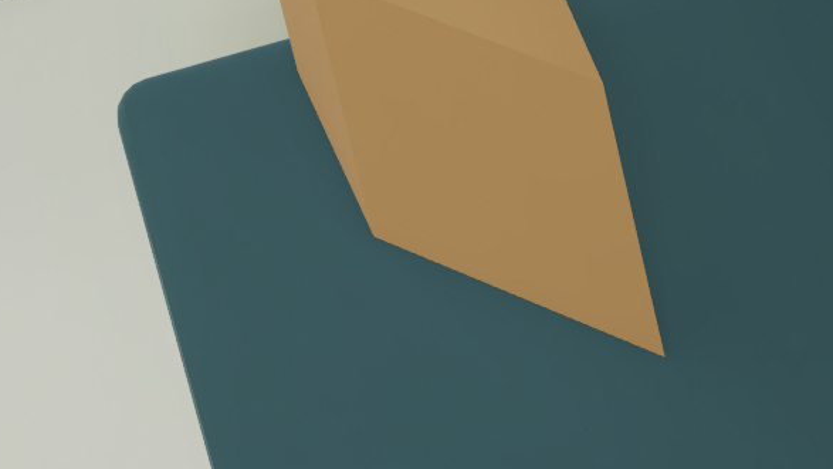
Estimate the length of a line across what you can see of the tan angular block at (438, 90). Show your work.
Physical size ≈ 20.0 cm
Edge pixels: (329, 140), (578, 28)
Apparent size = √((578 − 329)² + (140 − 28)²) = 273 px
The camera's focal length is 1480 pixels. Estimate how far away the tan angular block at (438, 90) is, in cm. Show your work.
Distance from the camera = focal length × physical size / apparent size = 1480 × 20.0 / 273 = 108.4 cm
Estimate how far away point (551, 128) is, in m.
1.009
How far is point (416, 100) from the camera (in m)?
1.032
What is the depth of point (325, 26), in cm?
103.9
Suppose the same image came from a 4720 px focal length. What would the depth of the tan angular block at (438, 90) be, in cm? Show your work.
Distance from the camera = focal length × physical size / apparent size = 4720 × 20.0 / 273 = 345.8 cm
